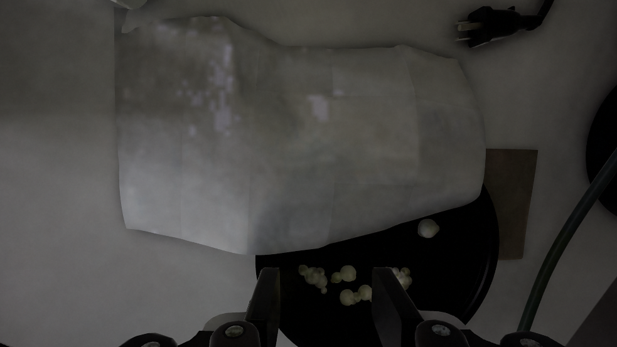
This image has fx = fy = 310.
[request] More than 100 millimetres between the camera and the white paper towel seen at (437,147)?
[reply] yes
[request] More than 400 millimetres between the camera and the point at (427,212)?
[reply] no
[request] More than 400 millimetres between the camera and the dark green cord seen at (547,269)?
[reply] no
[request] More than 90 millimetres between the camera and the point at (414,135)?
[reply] yes
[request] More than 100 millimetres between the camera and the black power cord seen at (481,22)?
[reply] yes
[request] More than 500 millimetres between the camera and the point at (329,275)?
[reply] no
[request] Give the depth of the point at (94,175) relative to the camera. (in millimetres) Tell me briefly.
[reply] It's about 248 millimetres away.
